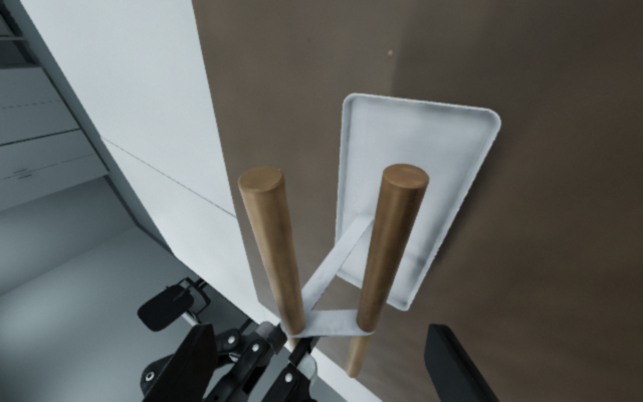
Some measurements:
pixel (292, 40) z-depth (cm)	24
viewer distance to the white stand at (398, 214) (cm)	7
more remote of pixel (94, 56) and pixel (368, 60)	pixel (94, 56)
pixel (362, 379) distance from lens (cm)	65
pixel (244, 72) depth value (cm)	30
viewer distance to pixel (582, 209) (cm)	18
